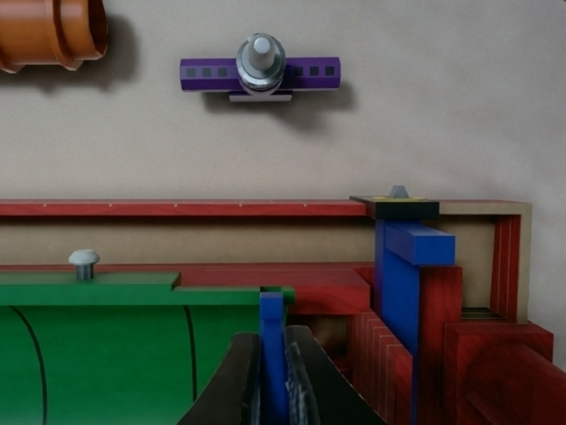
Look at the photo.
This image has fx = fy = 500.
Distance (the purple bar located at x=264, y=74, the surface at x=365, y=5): 3.5 inches.
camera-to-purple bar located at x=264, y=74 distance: 7.7 inches.
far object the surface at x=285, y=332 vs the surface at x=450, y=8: The surface at x=450, y=8.
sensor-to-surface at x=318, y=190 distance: 10.1 inches.
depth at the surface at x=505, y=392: 7.5 inches.
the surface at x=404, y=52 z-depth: 10.0 inches.
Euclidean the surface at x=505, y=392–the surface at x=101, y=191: 8.0 inches.
